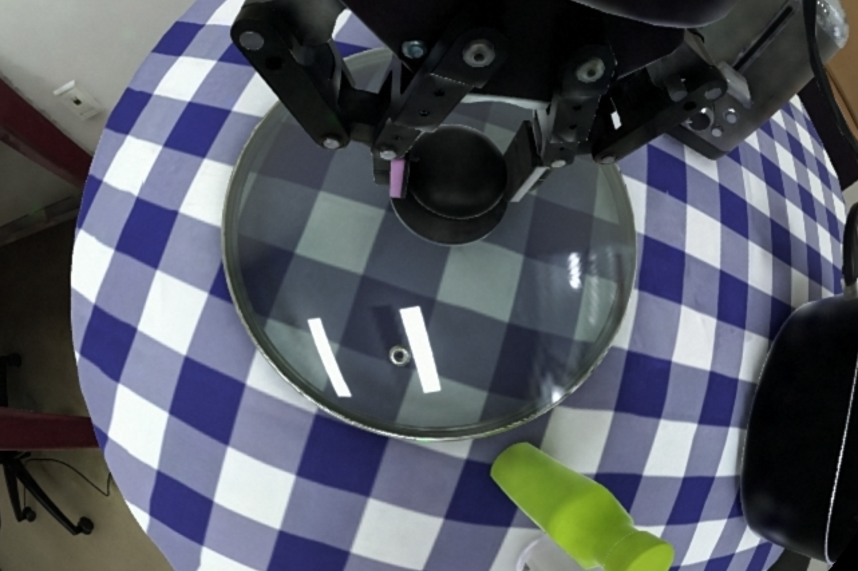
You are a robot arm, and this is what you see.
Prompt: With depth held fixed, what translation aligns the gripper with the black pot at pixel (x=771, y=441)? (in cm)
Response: 24.6 to the right / 17.5 down

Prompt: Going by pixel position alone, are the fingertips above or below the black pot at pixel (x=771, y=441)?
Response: above

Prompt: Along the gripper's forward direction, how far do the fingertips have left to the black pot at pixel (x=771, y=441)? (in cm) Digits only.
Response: 1.5

